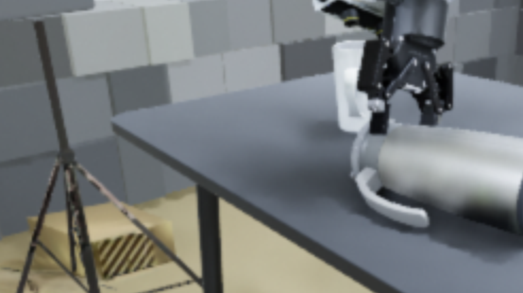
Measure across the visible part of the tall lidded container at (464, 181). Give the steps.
True span ≈ 8.8 cm
Edge pixels: (461, 216), (470, 132)
Apparent span = √((470 - 461)² + (216 - 132)²) = 84 px
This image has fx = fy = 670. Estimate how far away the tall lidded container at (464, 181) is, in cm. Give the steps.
Distance from the camera = focal length · true span / apparent span = 670 · 8.8 / 84 = 70.2 cm
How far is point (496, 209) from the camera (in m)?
0.66
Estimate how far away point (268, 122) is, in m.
1.11
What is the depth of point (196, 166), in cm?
92.3
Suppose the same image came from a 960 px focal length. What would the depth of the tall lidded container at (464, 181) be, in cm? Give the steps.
Distance from the camera = focal length · true span / apparent span = 960 · 8.8 / 84 = 100.6 cm
